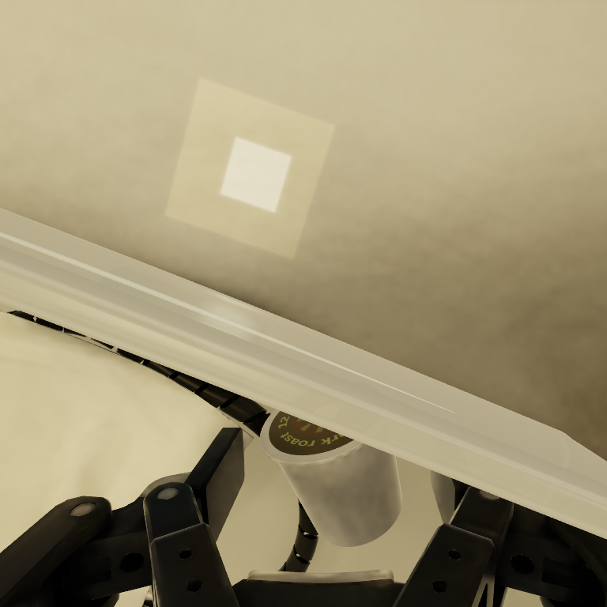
Hey, is the point at (x=556, y=87) within 79 millimetres of your fingertips right now? Reply YES or NO. NO.
Am I supposed to move up or down in my camera frame to point at the point at (x=113, y=469)? Down.
Give the two-axis move, ignoring depth, that centers the gripper on the point at (x=333, y=297). 2 millimetres left; 54 millimetres up.
My fingers vs the point at (x=113, y=469): how far apart, left to right? 94 millimetres left.
Still short of the point at (x=333, y=297) after the jaws advance 10 millimetres straight ahead? Reply YES or NO. YES.
